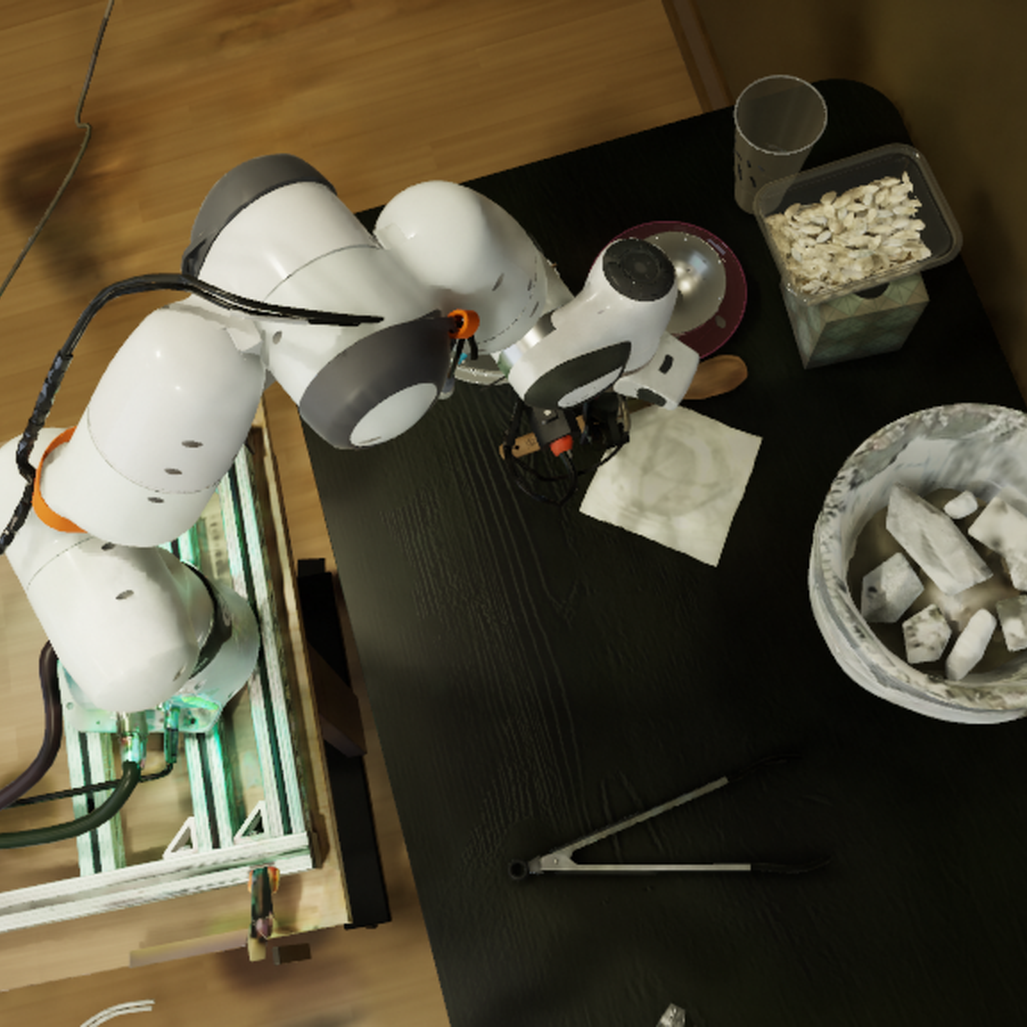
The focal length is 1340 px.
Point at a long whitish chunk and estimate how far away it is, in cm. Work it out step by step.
Position in the image: (911, 534)
Edges: (891, 493), (973, 585)
Size in the image = sqrt((973 - 891)^2 + (585 - 493)^2) = 123 px
True size: about 11.3 cm
Distance from the camera = focal length * true size / size in the image = 1340 * 11.3 / 123 = 123.1 cm
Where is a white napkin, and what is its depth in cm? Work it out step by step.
Position in the image: (687, 466)
Edges: (647, 538), (697, 413)
Size in the image = sqrt((697 - 647)^2 + (538 - 413)^2) = 135 px
True size: about 16.0 cm
Distance from the camera = focal length * true size / size in the image = 1340 * 16.0 / 135 = 158.8 cm
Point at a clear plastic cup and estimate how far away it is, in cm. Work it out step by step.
Position in the image: (797, 123)
Edges: (734, 143), (813, 145)
Size in the image = sqrt((813 - 734)^2 + (145 - 143)^2) = 79 px
True size: about 8.7 cm
Distance from the camera = focal length * true size / size in the image = 1340 * 8.7 / 79 = 147.6 cm
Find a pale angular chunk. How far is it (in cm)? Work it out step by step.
Position in the image: (899, 591)
Edges: (872, 571), (902, 613)
Size in the image = sqrt((902 - 872)^2 + (613 - 571)^2) = 52 px
True size: about 4.7 cm
Distance from the camera = focal length * true size / size in the image = 1340 * 4.7 / 52 = 121.1 cm
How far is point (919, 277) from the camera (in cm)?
143.1
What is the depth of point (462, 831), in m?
1.443
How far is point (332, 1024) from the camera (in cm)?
206.4
